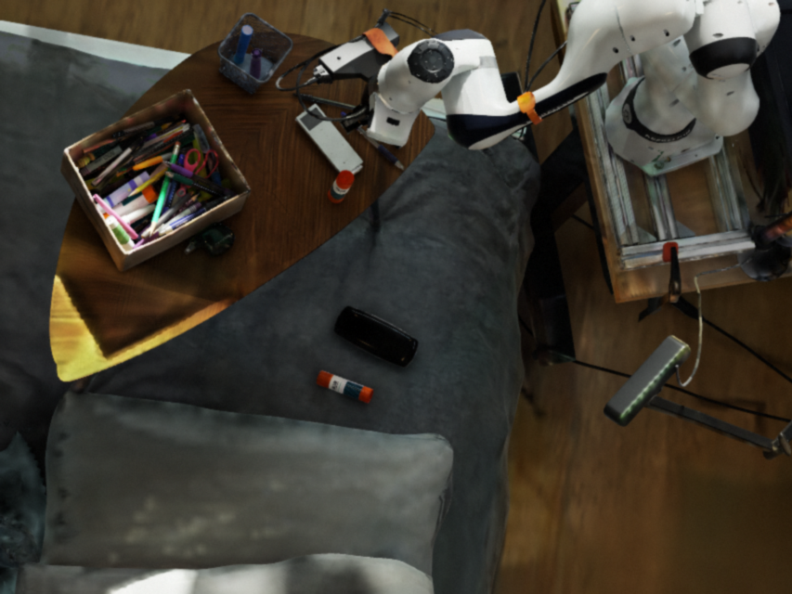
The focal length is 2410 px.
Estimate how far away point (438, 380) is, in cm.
449.7
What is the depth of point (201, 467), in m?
4.172
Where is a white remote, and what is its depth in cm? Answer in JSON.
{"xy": [322, 129], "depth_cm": 405.1}
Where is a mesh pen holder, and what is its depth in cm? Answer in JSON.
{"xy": [249, 83], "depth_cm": 400.2}
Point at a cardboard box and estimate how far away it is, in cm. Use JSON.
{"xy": [186, 102], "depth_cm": 395.6}
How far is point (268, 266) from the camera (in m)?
3.990
